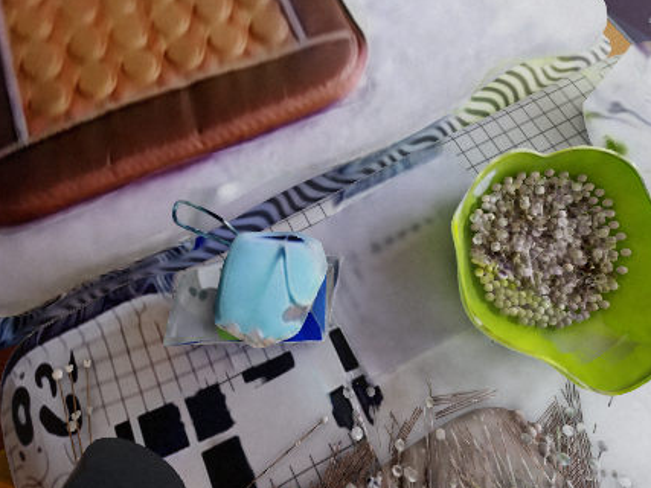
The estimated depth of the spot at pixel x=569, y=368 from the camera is 0.379 m.
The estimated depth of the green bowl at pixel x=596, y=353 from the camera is 0.390 m.
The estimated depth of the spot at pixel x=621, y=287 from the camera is 0.420 m.
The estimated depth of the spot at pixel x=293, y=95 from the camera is 0.409 m.
